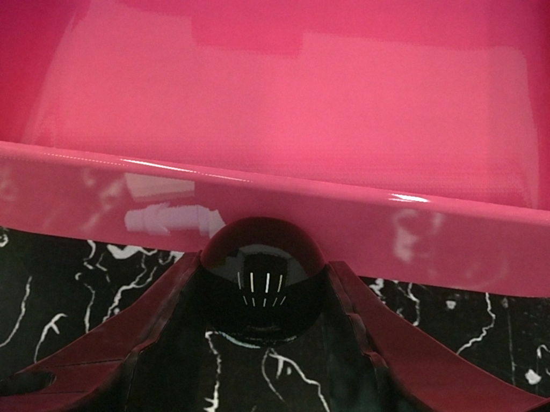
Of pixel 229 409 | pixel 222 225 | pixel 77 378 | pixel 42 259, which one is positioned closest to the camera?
pixel 77 378

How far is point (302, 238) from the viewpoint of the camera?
0.439 ft

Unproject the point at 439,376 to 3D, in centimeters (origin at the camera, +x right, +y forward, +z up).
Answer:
(2.1, 7.9, -2.2)

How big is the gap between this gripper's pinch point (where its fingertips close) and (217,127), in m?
0.056

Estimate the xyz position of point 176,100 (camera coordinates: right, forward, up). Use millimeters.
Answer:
(-31, 188, 33)

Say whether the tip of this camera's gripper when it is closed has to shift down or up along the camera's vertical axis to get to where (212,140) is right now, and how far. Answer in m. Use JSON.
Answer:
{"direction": "up", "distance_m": 0.030}

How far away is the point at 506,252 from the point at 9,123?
0.138 m

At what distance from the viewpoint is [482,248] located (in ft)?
0.452

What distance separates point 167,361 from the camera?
104 millimetres

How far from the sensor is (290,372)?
0.283 meters

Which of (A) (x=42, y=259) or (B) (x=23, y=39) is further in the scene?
(A) (x=42, y=259)

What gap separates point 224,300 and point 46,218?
0.059 m

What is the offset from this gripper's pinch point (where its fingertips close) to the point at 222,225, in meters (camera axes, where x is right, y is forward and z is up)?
(-0.010, 0.003, 0.006)

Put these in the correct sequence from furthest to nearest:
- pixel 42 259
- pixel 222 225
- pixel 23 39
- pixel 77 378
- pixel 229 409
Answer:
1. pixel 42 259
2. pixel 229 409
3. pixel 23 39
4. pixel 222 225
5. pixel 77 378

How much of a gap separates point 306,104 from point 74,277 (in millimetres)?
168

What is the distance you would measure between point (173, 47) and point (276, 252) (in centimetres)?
9.8

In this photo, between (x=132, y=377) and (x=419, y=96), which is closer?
(x=132, y=377)

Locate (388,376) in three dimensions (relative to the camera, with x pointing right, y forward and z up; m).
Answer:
(0.015, 0.081, -0.023)

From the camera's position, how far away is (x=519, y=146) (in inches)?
7.24

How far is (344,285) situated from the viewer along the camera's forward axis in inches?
4.81

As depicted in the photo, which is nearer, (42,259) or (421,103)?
(421,103)

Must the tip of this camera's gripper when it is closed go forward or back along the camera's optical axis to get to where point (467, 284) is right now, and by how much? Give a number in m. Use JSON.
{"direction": "forward", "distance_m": 0.019}

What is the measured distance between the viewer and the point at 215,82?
0.627 ft

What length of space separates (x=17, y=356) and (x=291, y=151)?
0.598 feet

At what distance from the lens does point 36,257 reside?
30.2cm

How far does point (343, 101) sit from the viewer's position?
189 mm

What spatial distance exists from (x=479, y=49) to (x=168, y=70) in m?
0.101
